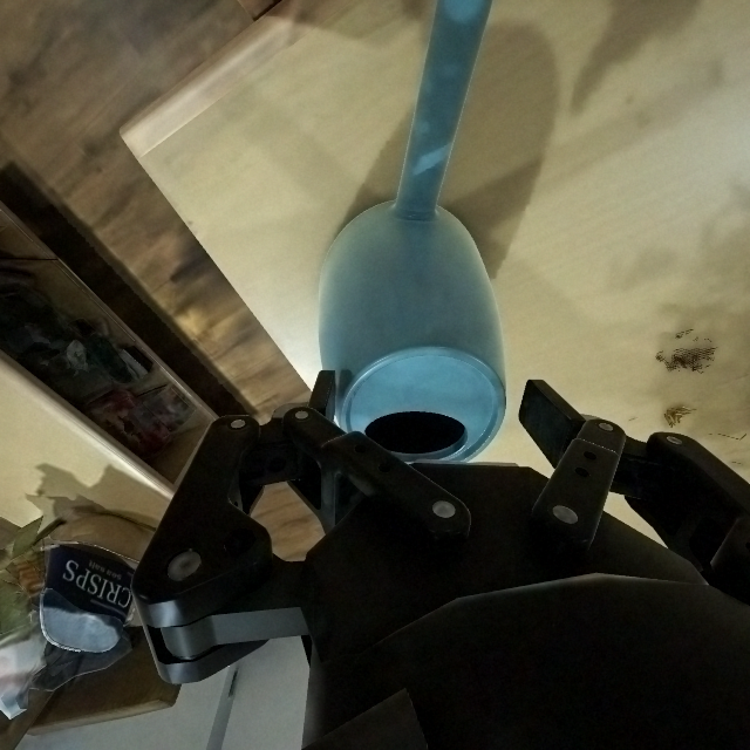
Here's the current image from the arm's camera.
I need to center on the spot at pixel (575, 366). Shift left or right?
right
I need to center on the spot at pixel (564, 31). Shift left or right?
right
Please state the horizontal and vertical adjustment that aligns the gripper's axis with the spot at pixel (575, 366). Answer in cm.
right 17.9 cm, then down 6.4 cm
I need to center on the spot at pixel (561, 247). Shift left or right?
right
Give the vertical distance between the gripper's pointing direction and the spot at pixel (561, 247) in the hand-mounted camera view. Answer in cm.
up 4.9 cm
